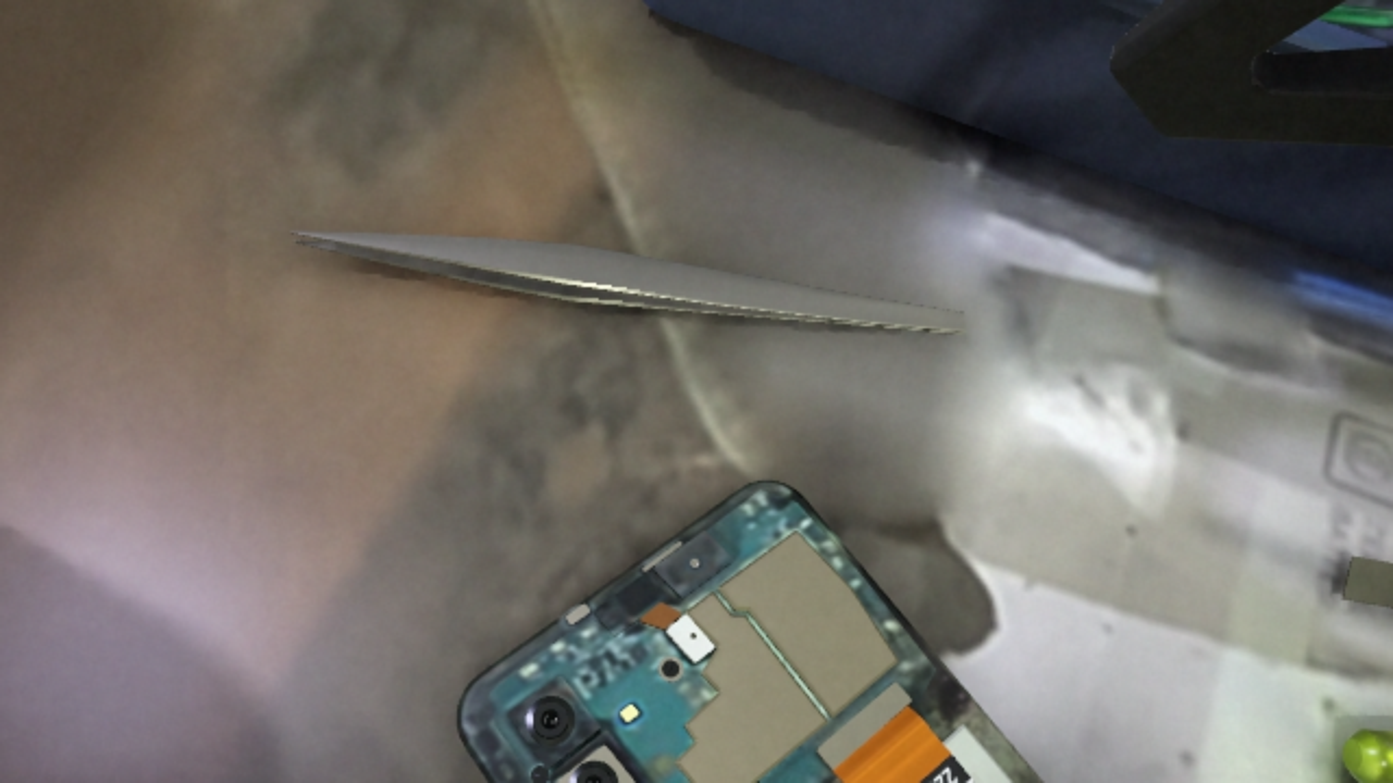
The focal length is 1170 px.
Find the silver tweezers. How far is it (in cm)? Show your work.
Position in the image: (475, 259)
Edges: (311, 246), (963, 312)
Size in pixels = √((963 − 311)² + (312 − 246)²) = 655 px
Actual size ≈ 13.1 cm
Distance from the camera = focal length × actual size / size in pixels = 1170 × 13.1 / 655 = 23.4 cm
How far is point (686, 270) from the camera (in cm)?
23.4
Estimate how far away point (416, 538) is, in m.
0.211
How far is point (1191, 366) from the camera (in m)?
0.243
